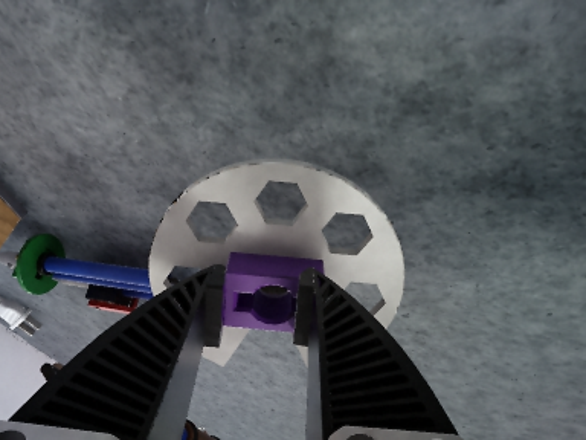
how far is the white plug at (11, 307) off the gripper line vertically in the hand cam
down: 19.0 centimeters
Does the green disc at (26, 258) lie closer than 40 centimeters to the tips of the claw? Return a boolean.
true
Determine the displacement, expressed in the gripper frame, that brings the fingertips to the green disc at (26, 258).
left: 14.7 centimeters; down: 8.1 centimeters; forward: 13.2 centimeters
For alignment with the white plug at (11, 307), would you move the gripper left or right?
left
